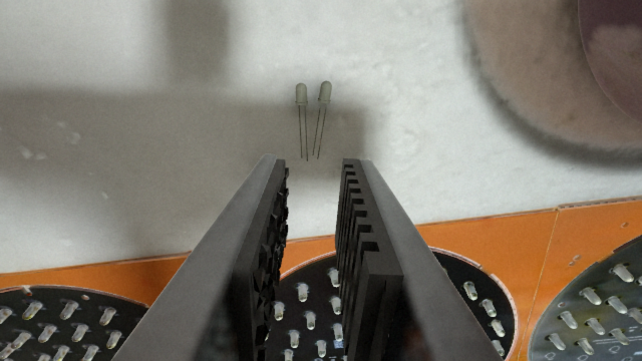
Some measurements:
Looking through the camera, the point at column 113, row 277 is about 156mm away.
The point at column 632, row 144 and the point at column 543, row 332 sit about 130mm from each other.
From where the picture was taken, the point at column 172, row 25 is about 107mm away.
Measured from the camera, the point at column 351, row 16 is 106mm away.
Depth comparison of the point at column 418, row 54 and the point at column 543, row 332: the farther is the point at column 543, row 332.
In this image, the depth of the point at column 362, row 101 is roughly 120mm.
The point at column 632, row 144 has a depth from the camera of 130mm.
